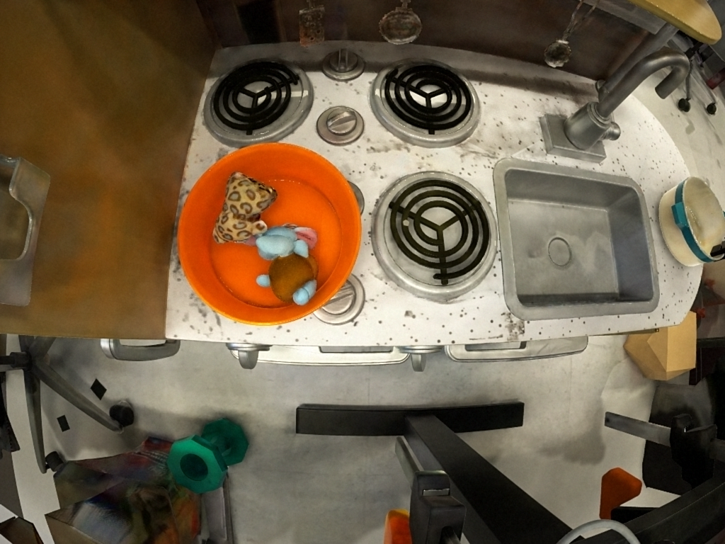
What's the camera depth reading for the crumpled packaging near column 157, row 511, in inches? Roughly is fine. 19
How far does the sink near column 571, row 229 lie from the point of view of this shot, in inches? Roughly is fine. 17
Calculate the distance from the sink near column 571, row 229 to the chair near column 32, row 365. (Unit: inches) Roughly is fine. 53
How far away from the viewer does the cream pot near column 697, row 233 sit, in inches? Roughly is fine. 15
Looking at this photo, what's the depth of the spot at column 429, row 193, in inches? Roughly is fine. 13
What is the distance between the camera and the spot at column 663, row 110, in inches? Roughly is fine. 44
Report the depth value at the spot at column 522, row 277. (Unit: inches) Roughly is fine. 16
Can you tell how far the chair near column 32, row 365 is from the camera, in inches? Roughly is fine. 27
